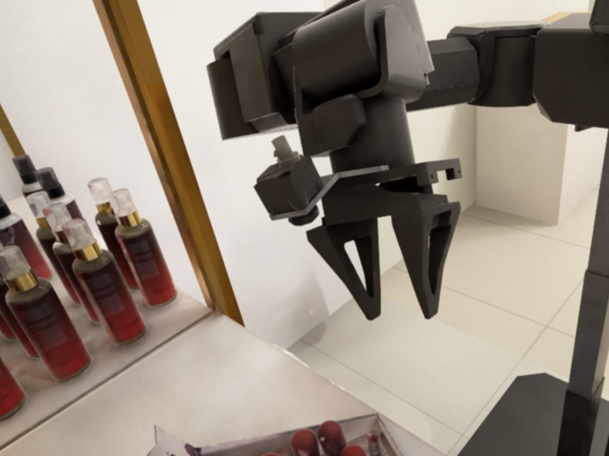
what depth is the spray bottle at x=95, y=268 at
(in millimeters)
598 millimeters.
In the real world, how long is the spray bottle at x=95, y=268 (millimeters)?
183 millimeters.
